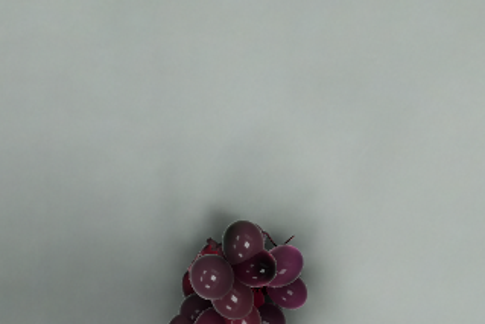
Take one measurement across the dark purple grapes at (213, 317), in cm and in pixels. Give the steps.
True size ≈ 5.2 cm
Edges: (172, 317), (285, 317)
Size in pixels = 285 − 172 = 113 px
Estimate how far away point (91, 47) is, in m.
0.203
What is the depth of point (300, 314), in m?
0.245
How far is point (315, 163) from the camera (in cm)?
22.8
